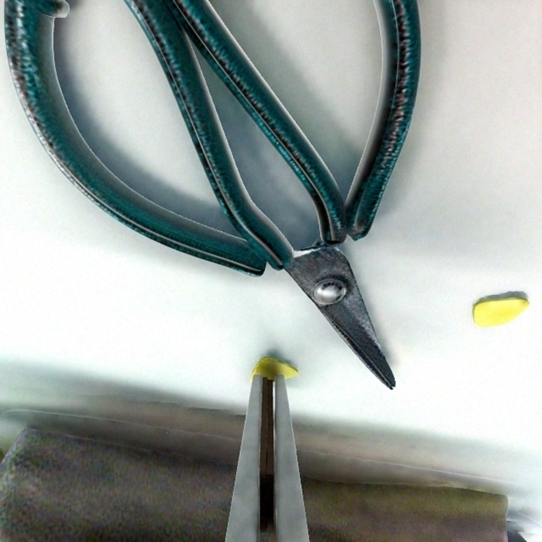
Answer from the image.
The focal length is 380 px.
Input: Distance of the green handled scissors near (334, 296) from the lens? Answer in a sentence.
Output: From the viewpoint of this photo, the green handled scissors near (334, 296) are 13.0 cm away.
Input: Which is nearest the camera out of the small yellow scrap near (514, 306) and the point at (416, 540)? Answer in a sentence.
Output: Of the point at (416, 540) and the small yellow scrap near (514, 306), the one nearer the lens is the small yellow scrap near (514, 306).
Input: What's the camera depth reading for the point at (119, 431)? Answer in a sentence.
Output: The distance between the lens and the point at (119, 431) is 19.2 cm.
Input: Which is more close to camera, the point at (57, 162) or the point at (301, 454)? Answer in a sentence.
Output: Of the point at (57, 162) and the point at (301, 454), the camera is closer to the point at (57, 162).
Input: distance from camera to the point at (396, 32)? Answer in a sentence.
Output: The distance between the lens and the point at (396, 32) is 8.6 cm.
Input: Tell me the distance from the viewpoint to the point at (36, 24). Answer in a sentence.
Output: Measured from the camera, the point at (36, 24) is 8.7 cm away.
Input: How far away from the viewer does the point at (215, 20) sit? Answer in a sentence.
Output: The camera depth at the point at (215, 20) is 8.6 cm.
